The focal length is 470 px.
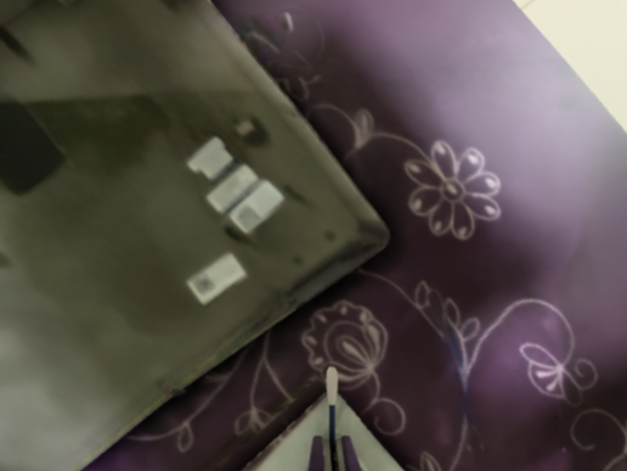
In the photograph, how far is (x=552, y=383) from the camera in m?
0.227

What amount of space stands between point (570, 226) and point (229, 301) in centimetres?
17.2

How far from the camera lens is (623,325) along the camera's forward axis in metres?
0.229

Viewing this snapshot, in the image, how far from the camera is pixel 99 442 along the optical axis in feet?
0.722

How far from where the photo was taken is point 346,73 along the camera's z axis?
0.235 meters

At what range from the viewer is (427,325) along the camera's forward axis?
23.0 centimetres

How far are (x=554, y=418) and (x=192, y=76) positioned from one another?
244 millimetres

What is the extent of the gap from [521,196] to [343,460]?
0.151 m

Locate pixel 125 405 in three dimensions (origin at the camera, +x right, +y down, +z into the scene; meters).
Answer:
(-0.090, 0.082, 0.223)

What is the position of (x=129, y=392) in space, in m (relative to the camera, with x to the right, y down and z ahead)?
(-0.089, 0.076, 0.224)

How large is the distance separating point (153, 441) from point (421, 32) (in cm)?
24.2

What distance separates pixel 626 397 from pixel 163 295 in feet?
0.760

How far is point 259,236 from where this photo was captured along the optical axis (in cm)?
22.7

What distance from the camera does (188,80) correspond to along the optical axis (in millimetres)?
230

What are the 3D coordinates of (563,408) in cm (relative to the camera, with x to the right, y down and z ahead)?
(12.2, 8.4, 22.7)

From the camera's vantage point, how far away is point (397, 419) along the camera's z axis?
0.746ft

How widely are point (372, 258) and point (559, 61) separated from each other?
136 millimetres

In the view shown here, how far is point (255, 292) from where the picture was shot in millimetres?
225
